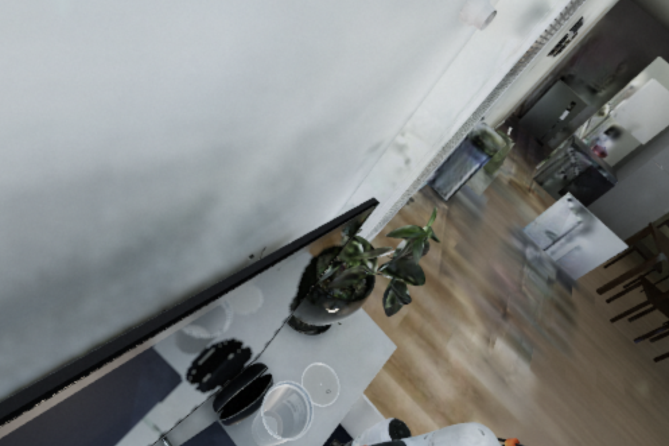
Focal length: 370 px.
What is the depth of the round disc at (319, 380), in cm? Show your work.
Real span ≈ 11.2 cm
Edge pixels: (311, 365), (332, 402)
Span in pixels = sqrt((332 - 311)^2 + (402 - 365)^2) = 43 px
Depth = focal length * real span / span in pixels = 370 * 11.2 / 43 = 96.4 cm
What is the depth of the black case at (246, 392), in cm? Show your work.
Real span ≈ 14.3 cm
Edge pixels: (219, 420), (265, 374)
Span in pixels = sqrt((265 - 219)^2 + (420 - 374)^2) = 65 px
Depth = focal length * real span / span in pixels = 370 * 14.3 / 65 = 81.4 cm
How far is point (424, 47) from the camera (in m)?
0.94
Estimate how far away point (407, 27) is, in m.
0.78
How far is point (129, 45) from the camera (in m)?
0.35
